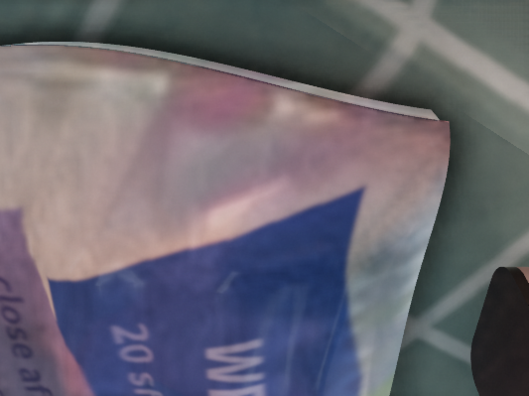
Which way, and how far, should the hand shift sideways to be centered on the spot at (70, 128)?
0.017 m left
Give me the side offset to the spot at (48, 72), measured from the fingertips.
0.020 m left
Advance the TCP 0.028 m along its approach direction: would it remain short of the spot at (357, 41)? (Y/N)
N
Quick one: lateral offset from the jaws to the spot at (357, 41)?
0.024 m right
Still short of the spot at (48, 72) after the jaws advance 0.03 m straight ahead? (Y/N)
N
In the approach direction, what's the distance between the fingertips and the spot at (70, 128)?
0.007 m
